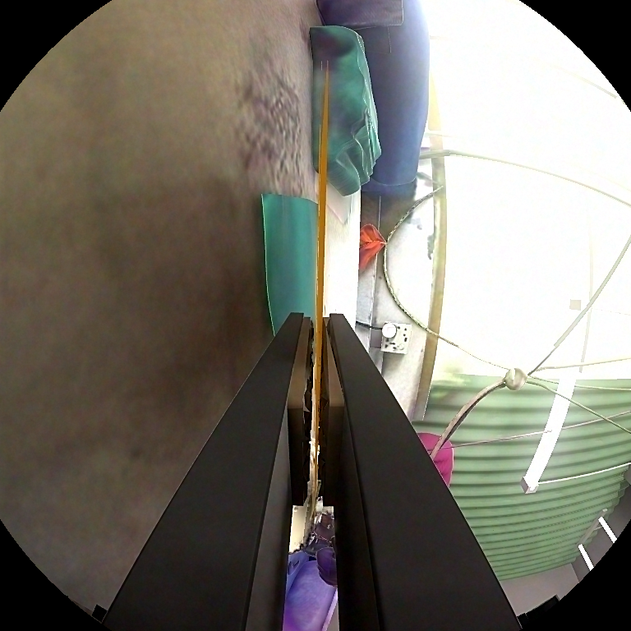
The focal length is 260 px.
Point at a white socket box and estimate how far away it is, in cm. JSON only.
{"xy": [393, 343], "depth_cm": 74.6}
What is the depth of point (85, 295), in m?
0.064
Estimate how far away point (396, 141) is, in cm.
55.7
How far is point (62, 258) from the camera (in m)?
0.053
